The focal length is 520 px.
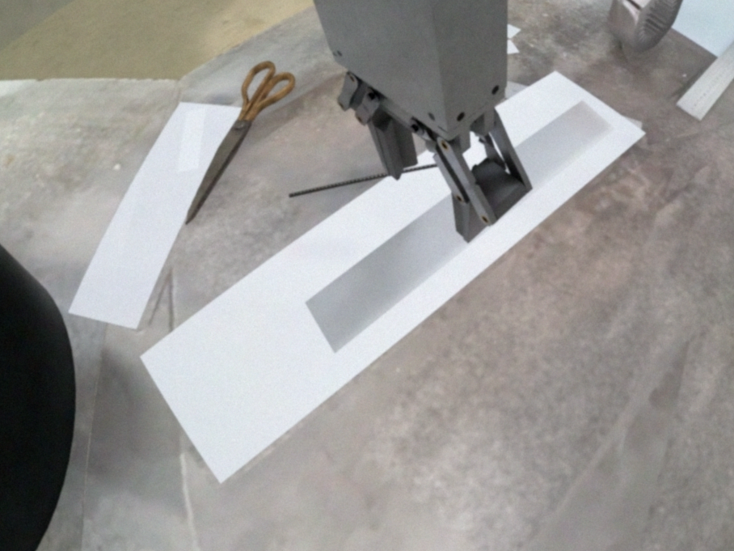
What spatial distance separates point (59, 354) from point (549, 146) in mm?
438

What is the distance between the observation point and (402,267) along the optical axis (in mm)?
380

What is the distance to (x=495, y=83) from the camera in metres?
0.22

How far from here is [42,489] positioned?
0.30m

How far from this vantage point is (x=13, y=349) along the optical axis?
0.29m

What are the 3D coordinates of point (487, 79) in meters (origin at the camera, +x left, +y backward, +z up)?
(-0.051, -0.215, 0.087)

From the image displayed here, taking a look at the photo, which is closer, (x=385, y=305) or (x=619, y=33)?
(x=385, y=305)

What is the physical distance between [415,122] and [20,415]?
0.30 metres

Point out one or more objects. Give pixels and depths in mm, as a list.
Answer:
- narrow white strip (187, 157): 459 mm
- long light grey strip (560, 147): 428 mm
- flat white rectangular sheet (142, 243): 417 mm
- scissors (237, 129): 465 mm
- grey octagonal block (649, 19): 502 mm

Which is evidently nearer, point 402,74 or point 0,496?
point 402,74

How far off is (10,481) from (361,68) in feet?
1.07

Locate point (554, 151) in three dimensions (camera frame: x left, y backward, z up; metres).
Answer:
(-0.161, -0.426, 0.109)

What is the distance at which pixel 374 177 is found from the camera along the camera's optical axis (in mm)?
425

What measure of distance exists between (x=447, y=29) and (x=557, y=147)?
0.948 feet

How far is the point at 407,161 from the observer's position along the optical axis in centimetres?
36.4

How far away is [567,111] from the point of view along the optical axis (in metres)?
0.45

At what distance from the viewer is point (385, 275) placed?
37.8cm
